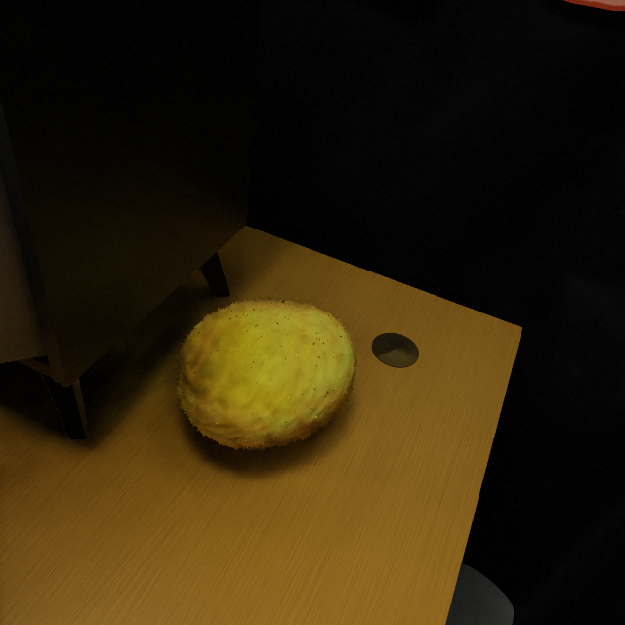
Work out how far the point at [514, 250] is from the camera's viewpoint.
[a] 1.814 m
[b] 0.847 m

b

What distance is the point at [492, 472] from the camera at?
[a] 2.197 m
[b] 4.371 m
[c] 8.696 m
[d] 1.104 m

d

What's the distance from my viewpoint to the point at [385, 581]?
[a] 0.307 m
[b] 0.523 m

b

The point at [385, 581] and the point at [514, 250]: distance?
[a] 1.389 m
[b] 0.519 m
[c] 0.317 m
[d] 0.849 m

b

